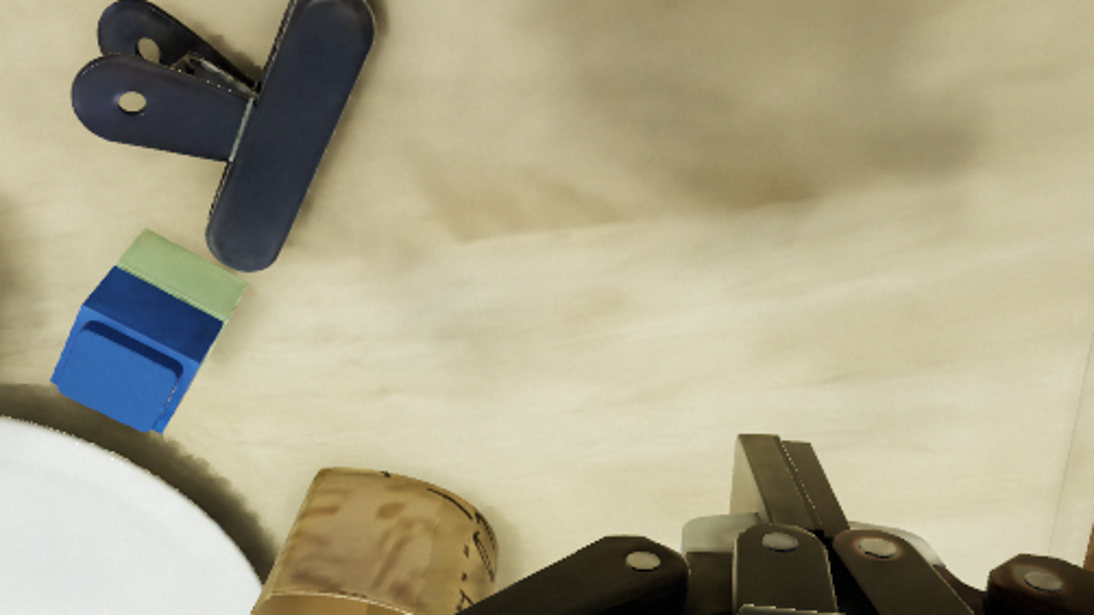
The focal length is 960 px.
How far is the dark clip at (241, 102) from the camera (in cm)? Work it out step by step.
Physical size: about 6.3 cm
Edge pixels: (98, 39), (328, 141)
Size in the image = sqrt((328 - 98)^2 + (141 - 39)^2) = 252 px
Depth = focal length * physical size / size in the image = 960 * 6.3 / 252 = 24.0 cm
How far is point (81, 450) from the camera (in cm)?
30.5
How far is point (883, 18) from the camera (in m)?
0.232
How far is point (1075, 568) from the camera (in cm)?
11.9
